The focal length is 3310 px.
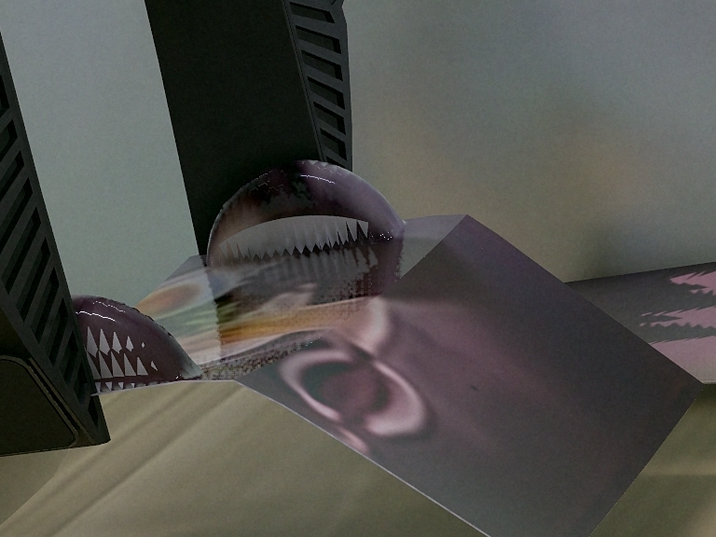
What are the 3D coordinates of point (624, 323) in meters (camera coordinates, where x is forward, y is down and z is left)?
(0.680, 0.011, -0.055)

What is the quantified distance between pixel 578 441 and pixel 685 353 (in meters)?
0.129

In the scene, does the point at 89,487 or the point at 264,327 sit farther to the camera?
the point at 89,487

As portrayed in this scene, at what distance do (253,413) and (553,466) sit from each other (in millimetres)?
184

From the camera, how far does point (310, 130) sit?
564 millimetres

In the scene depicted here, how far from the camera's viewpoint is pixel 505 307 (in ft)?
1.776

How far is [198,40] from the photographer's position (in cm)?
56.7

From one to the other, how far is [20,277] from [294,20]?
11.7 centimetres

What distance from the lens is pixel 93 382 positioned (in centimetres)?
47.7

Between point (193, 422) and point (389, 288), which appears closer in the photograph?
point (389, 288)

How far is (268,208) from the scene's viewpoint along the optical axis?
1.839 feet

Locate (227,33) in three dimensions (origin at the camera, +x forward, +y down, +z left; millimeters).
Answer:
(565, -40, 22)

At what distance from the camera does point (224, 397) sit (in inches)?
27.60

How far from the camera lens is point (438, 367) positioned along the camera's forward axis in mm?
513

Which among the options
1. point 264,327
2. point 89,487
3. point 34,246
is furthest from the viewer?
point 89,487

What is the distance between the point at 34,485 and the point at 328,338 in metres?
0.104

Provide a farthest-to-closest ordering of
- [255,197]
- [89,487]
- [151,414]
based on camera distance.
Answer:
1. [151,414]
2. [89,487]
3. [255,197]

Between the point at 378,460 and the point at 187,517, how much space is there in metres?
0.153

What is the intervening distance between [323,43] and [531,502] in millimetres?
121

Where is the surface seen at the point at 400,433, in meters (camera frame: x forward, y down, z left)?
(0.483, 0.024, -0.006)

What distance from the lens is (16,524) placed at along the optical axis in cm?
63.8

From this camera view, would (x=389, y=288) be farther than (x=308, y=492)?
No

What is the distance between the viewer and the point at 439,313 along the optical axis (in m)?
0.529
